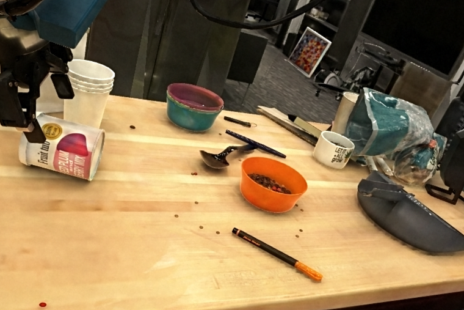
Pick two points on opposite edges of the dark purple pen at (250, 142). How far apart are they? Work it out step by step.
Actual span ≈ 13.9 cm
Opposite edges: (225, 131), (285, 157)
Apparent span = √((285 - 225)² + (157 - 131)²) = 65 px
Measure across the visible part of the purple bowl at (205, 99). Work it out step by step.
Actual span ≈ 12.0 cm
Opposite edges: (167, 87), (222, 105)
Apparent span = √((222 - 167)² + (105 - 87)²) = 58 px
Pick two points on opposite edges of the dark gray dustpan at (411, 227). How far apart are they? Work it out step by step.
Actual span ≈ 7.4 cm
Opposite edges: (402, 240), (427, 207)
Apparent span = √((427 - 402)² + (240 - 207)²) = 41 px
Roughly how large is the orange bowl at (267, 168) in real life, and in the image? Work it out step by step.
Actual span ≈ 10.5 cm
Opposite edges: (241, 173), (300, 197)
Apparent span = √((300 - 241)² + (197 - 173)²) = 64 px
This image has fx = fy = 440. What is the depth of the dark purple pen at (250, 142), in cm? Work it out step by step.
Depth = focal length × actual span / apparent span = 440 × 13.9 / 65 = 94.1 cm
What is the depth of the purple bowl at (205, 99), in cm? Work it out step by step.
Depth = focal length × actual span / apparent span = 440 × 12.0 / 58 = 91.0 cm
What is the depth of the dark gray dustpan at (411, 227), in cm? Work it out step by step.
Depth = focal length × actual span / apparent span = 440 × 7.4 / 41 = 79.4 cm
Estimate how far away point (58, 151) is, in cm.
60.0
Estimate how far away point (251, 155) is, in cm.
90.6
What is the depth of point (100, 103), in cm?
73.1
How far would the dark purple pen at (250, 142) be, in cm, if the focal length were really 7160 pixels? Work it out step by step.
Depth = focal length × actual span / apparent span = 7160 × 13.9 / 65 = 1531.1 cm
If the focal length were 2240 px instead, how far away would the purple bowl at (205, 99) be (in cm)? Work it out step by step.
Depth = focal length × actual span / apparent span = 2240 × 12.0 / 58 = 463.4 cm
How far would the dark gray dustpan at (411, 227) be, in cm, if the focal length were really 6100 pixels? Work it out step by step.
Depth = focal length × actual span / apparent span = 6100 × 7.4 / 41 = 1101.0 cm
